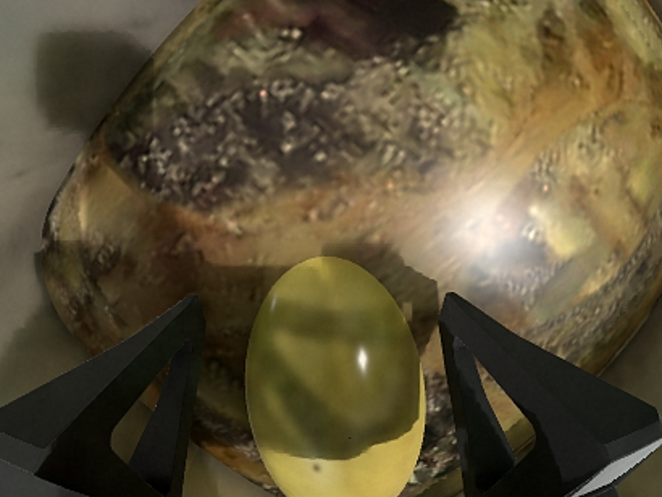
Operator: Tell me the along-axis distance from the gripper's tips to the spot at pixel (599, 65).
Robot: Still 3.7 centimetres.
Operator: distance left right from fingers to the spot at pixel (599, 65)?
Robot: That's 10.9 centimetres to the right.
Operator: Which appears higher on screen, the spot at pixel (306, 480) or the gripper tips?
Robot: The gripper tips are higher in the shot.
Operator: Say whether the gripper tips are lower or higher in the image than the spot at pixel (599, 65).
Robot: The gripper tips are lower in the image.
